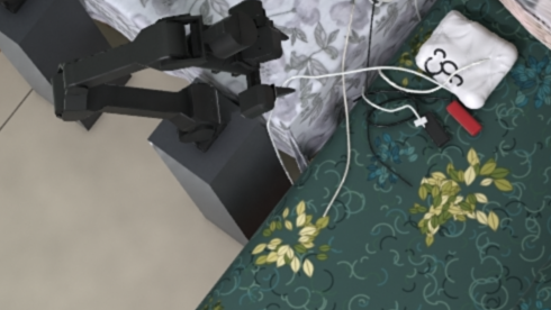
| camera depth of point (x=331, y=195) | 4.47 metres |
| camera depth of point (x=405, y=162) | 4.47 metres |
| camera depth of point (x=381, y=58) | 4.62 metres |
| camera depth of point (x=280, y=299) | 4.44 metres |
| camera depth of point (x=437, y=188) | 4.45 metres |
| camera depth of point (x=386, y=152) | 4.48 metres |
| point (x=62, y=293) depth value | 5.02 metres |
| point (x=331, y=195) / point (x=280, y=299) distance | 0.20 metres |
